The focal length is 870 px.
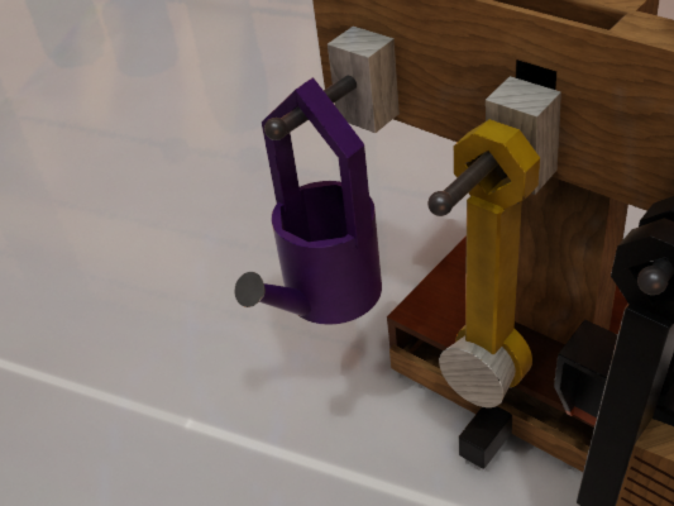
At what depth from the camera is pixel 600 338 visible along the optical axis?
0.309 meters

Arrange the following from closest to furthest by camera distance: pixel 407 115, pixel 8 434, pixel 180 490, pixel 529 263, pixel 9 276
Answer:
pixel 407 115, pixel 529 263, pixel 180 490, pixel 8 434, pixel 9 276

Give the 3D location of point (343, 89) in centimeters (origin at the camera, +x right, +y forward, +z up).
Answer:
(0.2, 32.6, 6.1)

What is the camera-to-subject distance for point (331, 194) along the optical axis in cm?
36.7

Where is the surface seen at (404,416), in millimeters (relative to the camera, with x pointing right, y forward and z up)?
(32, 419, -79)

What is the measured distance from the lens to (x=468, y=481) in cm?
38.9

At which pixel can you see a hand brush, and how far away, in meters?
(660, 468), 0.280 meters

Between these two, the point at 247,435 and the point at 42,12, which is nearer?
the point at 247,435

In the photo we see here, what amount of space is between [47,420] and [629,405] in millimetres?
294

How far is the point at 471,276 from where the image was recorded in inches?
12.73

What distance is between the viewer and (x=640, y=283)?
23.4 cm

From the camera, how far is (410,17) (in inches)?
12.41

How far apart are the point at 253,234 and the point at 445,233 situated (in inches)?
4.59

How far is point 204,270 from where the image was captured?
512mm

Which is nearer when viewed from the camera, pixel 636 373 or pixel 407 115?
pixel 636 373

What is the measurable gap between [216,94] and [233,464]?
33.1cm

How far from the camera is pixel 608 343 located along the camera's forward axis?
307mm

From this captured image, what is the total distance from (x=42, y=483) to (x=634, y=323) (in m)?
0.291

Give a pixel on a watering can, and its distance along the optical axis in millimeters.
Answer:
[314, 278], 348 millimeters
